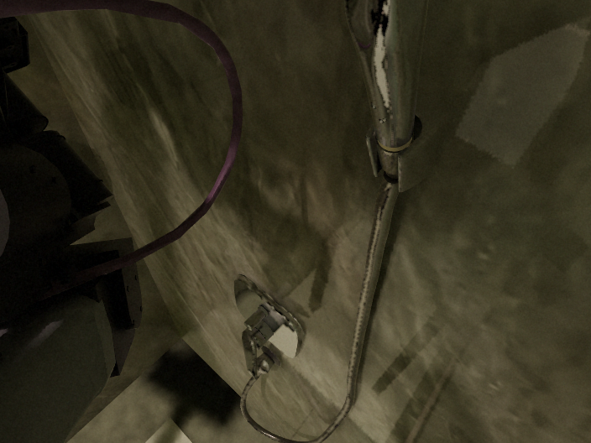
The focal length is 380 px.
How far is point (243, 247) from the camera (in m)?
0.584
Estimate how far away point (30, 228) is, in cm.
15.1
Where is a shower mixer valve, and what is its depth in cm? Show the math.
Location: (249, 299)
Edge pixels: (234, 289), (300, 347)
Span in pixels = sqrt((300 - 234)**2 + (347 - 289)**2) = 88 px
True span ~ 16.2 cm
Distance = focal length * true span / span in pixels = 380 * 16.2 / 88 = 70.0 cm
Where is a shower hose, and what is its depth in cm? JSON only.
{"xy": [373, 267], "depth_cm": 34.7}
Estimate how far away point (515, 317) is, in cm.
30.2
